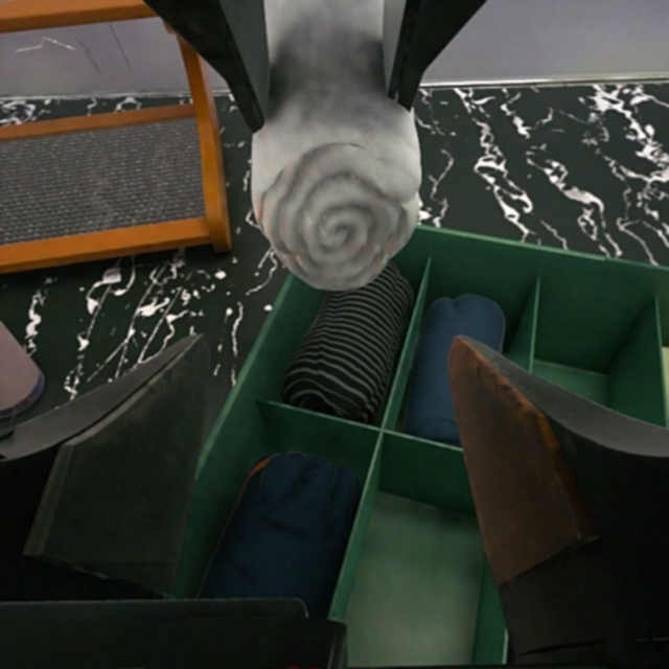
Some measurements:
I want to know the distance between the gripper fingertips and the spot at pixel (264, 423).
Answer: 0.130m
Which way, and how far, should the hand shift sideways to be centered on the spot at pixel (343, 10)?
Answer: right: 0.007m
Could you work out how far sideways the hand must move to line up with the spot at pixel (404, 267)?
Answer: right: 0.045m
